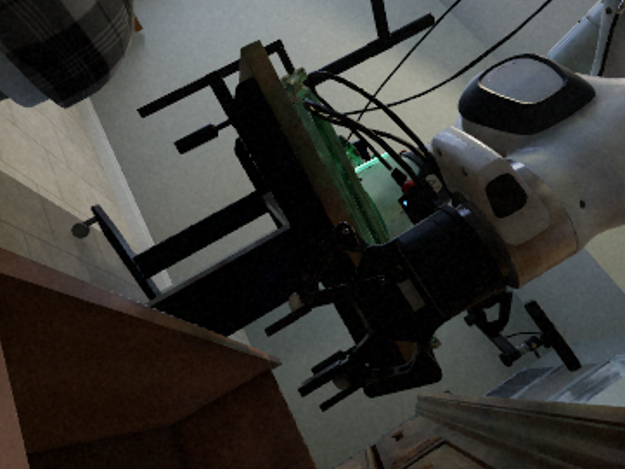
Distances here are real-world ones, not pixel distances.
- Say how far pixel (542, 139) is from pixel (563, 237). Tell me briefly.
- Best guess: 7.7cm.
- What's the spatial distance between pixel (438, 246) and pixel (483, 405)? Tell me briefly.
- The distance is about 62.5cm.
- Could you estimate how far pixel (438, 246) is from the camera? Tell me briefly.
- I'd say 27.9cm.
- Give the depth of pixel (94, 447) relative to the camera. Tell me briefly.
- 39.4cm, roughly.
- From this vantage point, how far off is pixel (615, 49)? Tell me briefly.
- I'd estimate 40.0cm.
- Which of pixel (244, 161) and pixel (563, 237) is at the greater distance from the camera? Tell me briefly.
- Probably pixel (244, 161).
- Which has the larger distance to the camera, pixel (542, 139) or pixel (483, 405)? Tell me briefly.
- Farther: pixel (483, 405)
